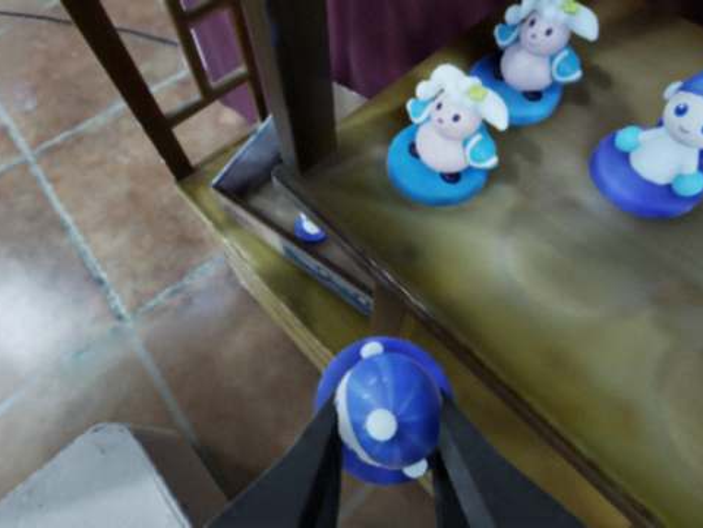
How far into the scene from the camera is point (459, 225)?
17.2cm

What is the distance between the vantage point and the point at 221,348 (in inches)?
32.43

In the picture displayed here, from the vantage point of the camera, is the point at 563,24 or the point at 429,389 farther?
the point at 563,24

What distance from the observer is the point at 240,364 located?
809mm

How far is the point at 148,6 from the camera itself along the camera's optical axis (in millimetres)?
1317

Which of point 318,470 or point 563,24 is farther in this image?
point 563,24

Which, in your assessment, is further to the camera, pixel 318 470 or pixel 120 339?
pixel 120 339

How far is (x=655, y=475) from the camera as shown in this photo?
13.0 centimetres

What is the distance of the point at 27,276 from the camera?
90.3 centimetres

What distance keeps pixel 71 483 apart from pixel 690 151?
69.0 centimetres

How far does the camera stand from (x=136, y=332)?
0.84 meters

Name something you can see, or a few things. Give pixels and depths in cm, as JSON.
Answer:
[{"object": "blue hatted figurine", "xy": [380, 426], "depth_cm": 8.1}, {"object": "lamb figurine", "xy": [453, 157], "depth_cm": 16.1}]

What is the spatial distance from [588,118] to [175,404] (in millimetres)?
819

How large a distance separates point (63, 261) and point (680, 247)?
3.613 ft

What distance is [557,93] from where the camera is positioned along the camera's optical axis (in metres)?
0.19

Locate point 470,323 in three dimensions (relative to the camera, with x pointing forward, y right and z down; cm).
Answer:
(15.3, 4.5, 2.2)

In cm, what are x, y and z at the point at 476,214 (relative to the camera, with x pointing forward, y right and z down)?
(17.4, 5.3, -2.1)

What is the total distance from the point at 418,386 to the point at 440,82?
11.5cm
